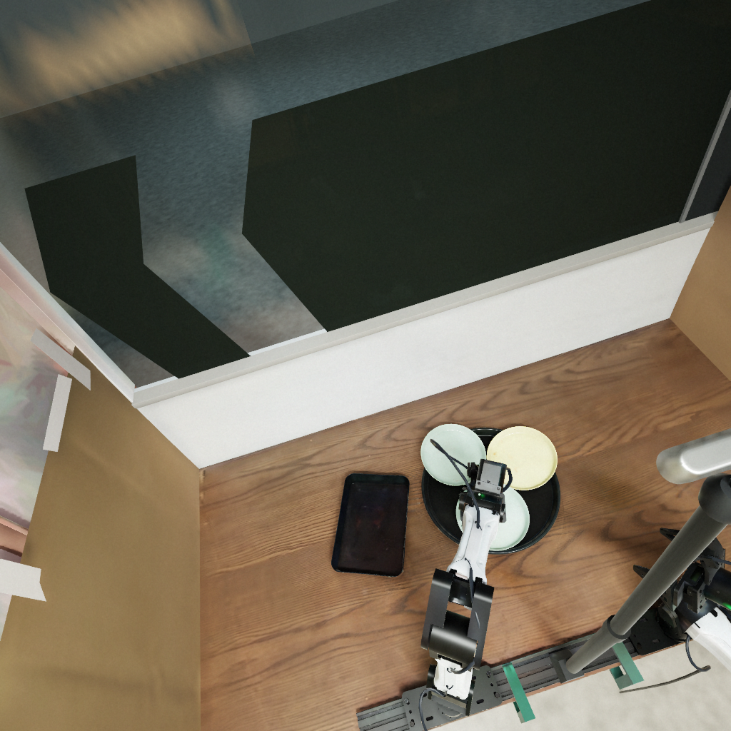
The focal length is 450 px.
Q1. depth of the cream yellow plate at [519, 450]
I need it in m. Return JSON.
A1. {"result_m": 1.28}

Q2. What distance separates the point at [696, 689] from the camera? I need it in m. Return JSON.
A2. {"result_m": 1.46}

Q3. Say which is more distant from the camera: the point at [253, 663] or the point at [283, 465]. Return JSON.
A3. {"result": "point at [283, 465]"}

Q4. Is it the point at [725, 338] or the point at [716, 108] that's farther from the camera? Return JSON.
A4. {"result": "point at [725, 338]"}

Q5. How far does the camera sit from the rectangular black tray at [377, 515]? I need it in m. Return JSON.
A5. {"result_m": 1.25}

